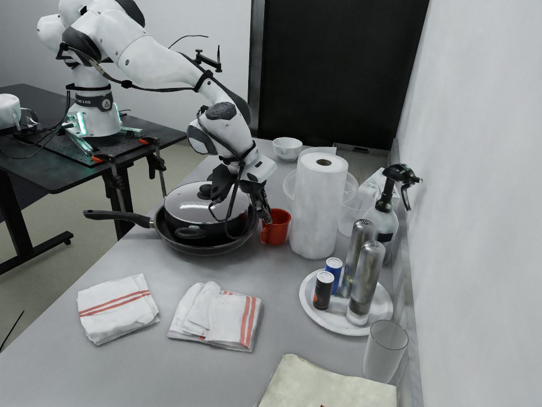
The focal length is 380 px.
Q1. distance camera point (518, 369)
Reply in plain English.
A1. That's 0.349 metres.

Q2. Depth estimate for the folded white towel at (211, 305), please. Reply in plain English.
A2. About 0.867 metres.

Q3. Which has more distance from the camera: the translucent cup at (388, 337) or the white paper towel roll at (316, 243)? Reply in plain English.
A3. It would be the white paper towel roll.

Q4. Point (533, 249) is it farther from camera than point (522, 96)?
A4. nope

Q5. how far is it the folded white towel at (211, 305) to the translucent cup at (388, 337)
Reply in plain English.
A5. Straight line: 0.391 metres.

